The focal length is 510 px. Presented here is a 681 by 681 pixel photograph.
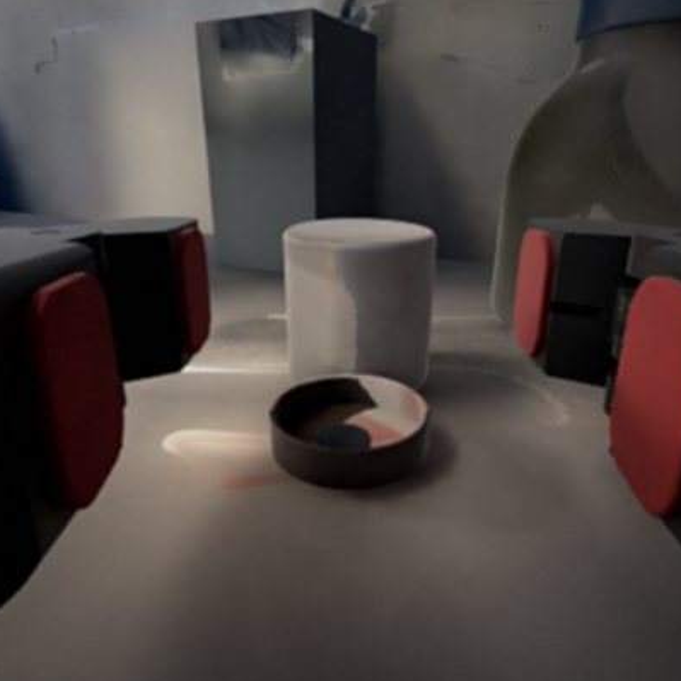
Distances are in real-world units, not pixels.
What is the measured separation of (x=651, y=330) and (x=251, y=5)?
582mm

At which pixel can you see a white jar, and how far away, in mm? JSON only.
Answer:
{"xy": [386, 275], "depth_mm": 206}

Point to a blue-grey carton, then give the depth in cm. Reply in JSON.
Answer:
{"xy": [258, 89], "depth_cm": 40.6}

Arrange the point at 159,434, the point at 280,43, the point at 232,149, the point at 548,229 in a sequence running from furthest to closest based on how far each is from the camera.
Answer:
the point at 232,149 > the point at 280,43 > the point at 159,434 > the point at 548,229

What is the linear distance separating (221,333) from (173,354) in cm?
17.8

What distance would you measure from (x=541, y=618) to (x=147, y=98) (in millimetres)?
690

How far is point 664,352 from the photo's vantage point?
0.074m

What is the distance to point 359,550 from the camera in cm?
14.6

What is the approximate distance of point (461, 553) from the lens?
0.145 m

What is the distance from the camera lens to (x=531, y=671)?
112mm

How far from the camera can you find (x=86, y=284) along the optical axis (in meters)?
0.081

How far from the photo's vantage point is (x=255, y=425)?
21.1 centimetres

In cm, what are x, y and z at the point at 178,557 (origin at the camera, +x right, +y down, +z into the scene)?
(-4.5, 6.1, 14.4)

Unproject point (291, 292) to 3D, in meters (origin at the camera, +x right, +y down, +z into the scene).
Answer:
(-0.021, -0.020, 0.227)

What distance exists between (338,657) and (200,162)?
2.003 feet

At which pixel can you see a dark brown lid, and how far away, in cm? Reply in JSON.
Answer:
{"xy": [362, 401], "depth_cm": 22.2}

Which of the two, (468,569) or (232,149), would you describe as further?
(232,149)

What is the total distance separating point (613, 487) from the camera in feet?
0.566

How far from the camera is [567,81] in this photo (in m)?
0.282

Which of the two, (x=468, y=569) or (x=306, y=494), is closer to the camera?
(x=468, y=569)
